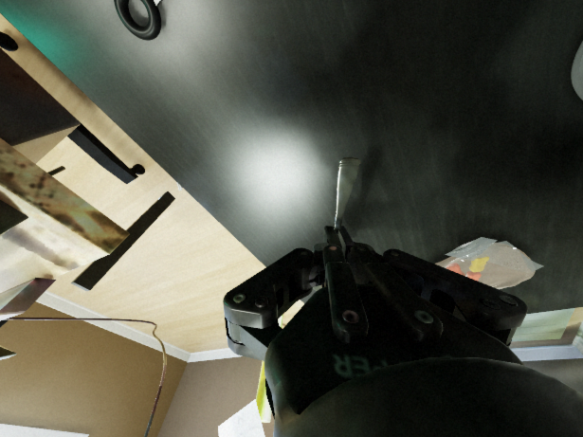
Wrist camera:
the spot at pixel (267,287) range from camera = 3.6 in
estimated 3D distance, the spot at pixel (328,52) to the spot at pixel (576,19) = 5.0 in
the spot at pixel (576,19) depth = 4.1 in
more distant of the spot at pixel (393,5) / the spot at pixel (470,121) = the spot at pixel (470,121)
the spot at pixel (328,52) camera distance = 4.8 in
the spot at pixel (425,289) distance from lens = 4.1 in
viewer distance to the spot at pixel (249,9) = 4.5 in
